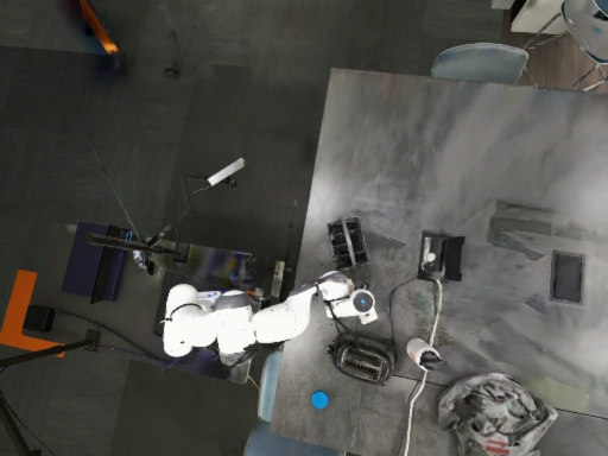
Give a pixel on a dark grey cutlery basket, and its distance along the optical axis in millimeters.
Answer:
(354,219), 1532 millimeters

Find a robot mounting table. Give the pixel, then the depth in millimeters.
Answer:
[178,260], 1664 millimeters

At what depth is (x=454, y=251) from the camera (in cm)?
150.7

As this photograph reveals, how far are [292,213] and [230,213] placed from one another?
19.84 inches

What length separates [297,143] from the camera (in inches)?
107.48

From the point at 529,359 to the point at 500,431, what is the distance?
0.32 meters

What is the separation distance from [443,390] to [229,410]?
5.441 ft

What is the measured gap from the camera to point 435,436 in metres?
1.44

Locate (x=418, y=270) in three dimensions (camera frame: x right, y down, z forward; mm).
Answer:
(529, 195, 1544)

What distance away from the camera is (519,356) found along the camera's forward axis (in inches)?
56.87

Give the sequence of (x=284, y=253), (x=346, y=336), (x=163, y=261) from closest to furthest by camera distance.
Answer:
(x=346, y=336), (x=163, y=261), (x=284, y=253)

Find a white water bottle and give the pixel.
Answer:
(416,348)

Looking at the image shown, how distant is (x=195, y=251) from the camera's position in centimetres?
167.3

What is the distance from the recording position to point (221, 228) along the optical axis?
2.69m

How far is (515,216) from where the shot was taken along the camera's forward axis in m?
1.54

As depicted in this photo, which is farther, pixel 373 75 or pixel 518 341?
pixel 373 75

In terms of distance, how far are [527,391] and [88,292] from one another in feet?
6.62

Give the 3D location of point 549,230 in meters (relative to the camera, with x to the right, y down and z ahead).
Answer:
(1.108, 0.013, 1.510)

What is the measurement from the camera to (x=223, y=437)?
2.44 meters

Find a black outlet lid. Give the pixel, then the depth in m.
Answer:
[454, 253], 1.504 m

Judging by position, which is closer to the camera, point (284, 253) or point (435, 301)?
point (435, 301)

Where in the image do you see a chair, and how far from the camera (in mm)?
(583, 17), 1831 mm
